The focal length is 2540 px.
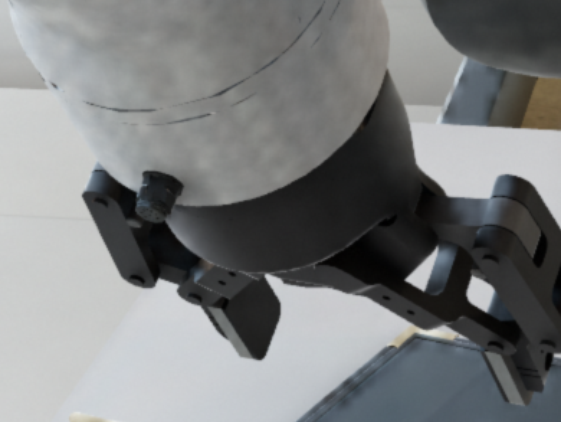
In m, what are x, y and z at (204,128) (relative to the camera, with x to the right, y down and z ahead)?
(-0.019, -0.020, 0.629)

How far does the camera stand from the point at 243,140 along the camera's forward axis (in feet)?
2.086

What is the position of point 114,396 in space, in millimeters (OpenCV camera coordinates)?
(-77, 86, 1178)

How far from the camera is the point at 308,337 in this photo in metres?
1.228

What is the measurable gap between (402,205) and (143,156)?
92 mm

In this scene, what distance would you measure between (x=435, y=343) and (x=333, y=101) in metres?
0.566

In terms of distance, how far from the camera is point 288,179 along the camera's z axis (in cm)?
65.4

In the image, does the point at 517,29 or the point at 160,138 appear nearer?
the point at 517,29

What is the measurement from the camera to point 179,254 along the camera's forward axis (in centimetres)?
79.2

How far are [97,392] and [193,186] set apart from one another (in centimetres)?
54.3

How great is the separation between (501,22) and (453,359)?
658 millimetres

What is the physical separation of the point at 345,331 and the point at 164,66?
0.631 m

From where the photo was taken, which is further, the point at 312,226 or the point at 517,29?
the point at 312,226

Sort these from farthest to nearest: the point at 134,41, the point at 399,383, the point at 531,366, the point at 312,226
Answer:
the point at 399,383 > the point at 531,366 > the point at 312,226 > the point at 134,41

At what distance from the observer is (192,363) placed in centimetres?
120.7

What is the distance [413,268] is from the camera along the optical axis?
730 millimetres

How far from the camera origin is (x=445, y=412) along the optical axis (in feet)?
3.723

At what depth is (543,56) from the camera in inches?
21.37

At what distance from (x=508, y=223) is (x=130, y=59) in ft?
0.458

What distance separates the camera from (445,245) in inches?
29.61

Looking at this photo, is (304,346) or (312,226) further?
(304,346)

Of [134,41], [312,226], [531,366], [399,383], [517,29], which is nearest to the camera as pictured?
[517,29]

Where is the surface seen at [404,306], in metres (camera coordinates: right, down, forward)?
(0.036, 0.028, 0.735)
